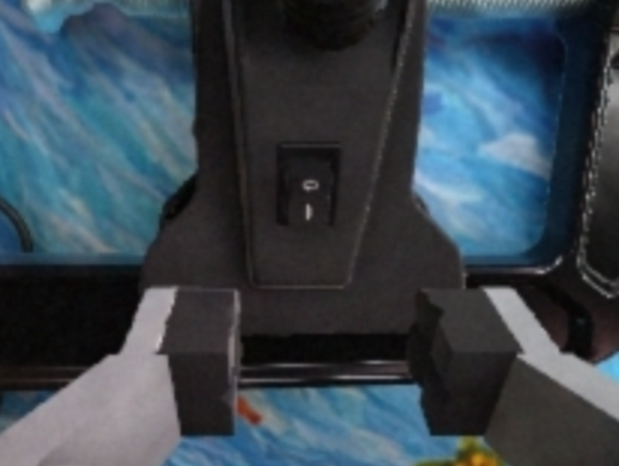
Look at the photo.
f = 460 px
### The desk lamp at 271,187 nearer to the lens than the spot at pixel 521,419?
A: Yes B: No
B: No

### Tell me the distance from the viewpoint to the spot at pixel 596,332.
A: 2.8 inches B: 6.1 inches
B: 6.1 inches

### Where along the depth axis is the spot at pixel 307,160, counting from the camera?
A: 2.9 inches B: 1.4 inches C: 4.1 inches D: 2.0 inches
C: 4.1 inches

### At what distance from the camera does the spot at pixel 241,323 appear?
A: 11.1 inches B: 15.9 inches C: 5.4 inches D: 7.8 inches
C: 5.4 inches

### What's the camera's distance to the spot at pixel 578,148?
A: 5.8 inches B: 0.7 inches C: 2.9 inches D: 1.5 inches
A: 5.8 inches

### how far away is the spot at pixel 344,220 from the camera in this shot
A: 20.2 inches B: 12.2 inches C: 4.4 inches D: 7.4 inches
C: 4.4 inches

### distance camera the spot at pixel 271,365
A: 11.0 inches B: 6.0 inches C: 1.8 inches D: 3.3 inches
B: 6.0 inches

